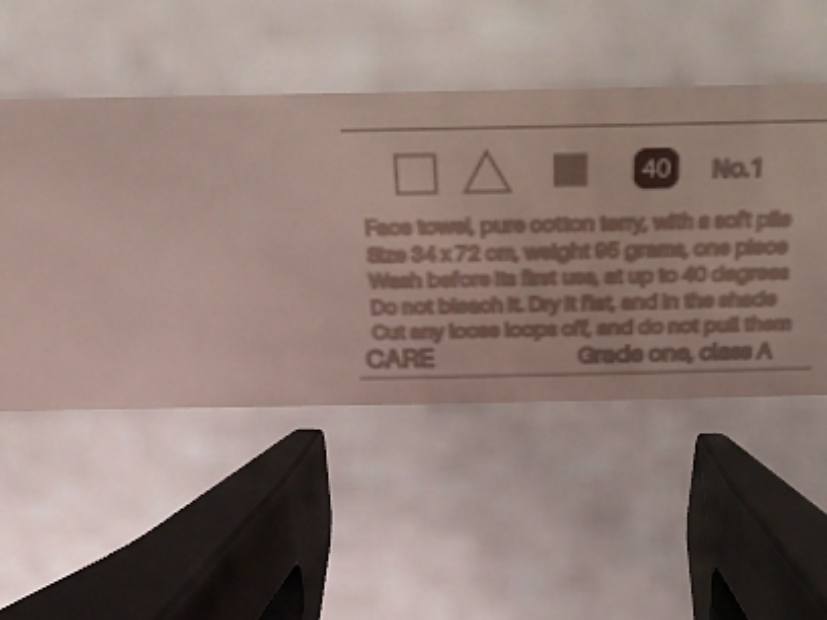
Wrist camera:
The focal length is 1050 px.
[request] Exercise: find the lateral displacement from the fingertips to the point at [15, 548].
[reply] Left 70 mm.
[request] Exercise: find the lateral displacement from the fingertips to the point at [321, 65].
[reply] Left 22 mm.
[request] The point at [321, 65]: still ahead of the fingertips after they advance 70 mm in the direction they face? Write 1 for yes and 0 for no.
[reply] 0
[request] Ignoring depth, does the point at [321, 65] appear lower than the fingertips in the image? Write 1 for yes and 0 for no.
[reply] 0.
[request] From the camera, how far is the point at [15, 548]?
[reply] 147 mm.
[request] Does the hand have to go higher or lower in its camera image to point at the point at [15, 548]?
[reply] Down.
